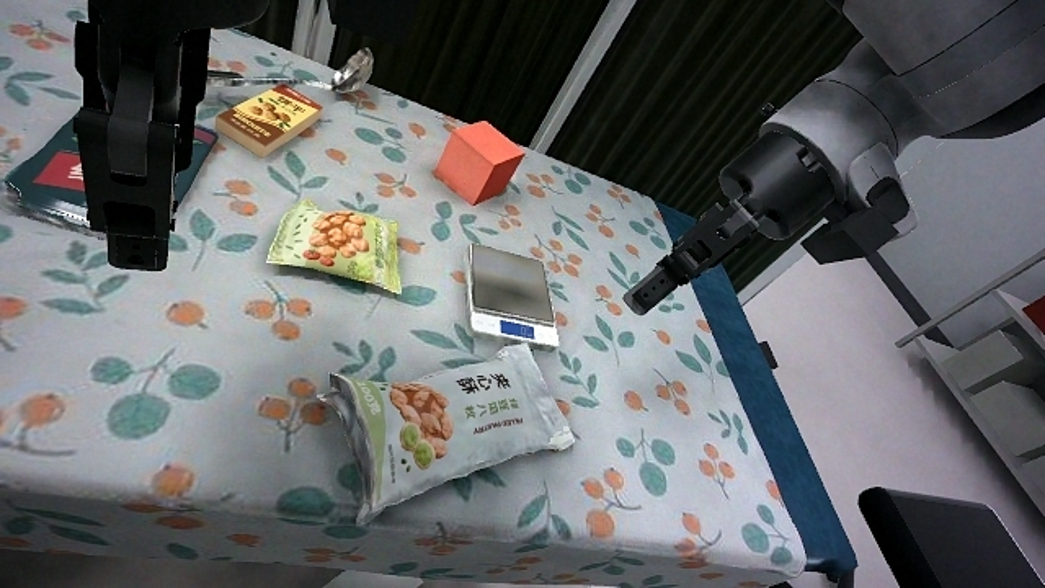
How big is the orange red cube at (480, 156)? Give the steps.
Physical span ≈ 9.8 cm
Edge pixels: (454, 190), (500, 132)
Apparent span = √((500 - 454)² + (190 - 132)²) = 74 px
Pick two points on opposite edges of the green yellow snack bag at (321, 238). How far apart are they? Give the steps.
Physical span ≈ 10.9 cm
Edge pixels: (279, 228), (396, 256)
Apparent span = √((396 - 279)² + (256 - 228)²) = 120 px
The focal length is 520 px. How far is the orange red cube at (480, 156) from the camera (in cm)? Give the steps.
Distance from the camera = focal length · physical span / apparent span = 520 · 9.8 / 74 = 68.9 cm
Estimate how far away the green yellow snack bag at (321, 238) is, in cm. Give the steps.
Distance from the camera = focal length · physical span / apparent span = 520 · 10.9 / 120 = 47.2 cm
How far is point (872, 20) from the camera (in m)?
0.318
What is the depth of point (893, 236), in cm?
36.1
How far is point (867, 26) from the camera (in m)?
0.326
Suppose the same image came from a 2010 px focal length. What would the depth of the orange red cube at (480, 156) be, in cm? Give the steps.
Distance from the camera = focal length · physical span / apparent span = 2010 · 9.8 / 74 = 266.2 cm
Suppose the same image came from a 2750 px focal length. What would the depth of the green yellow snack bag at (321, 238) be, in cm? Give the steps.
Distance from the camera = focal length · physical span / apparent span = 2750 · 10.9 / 120 = 249.8 cm
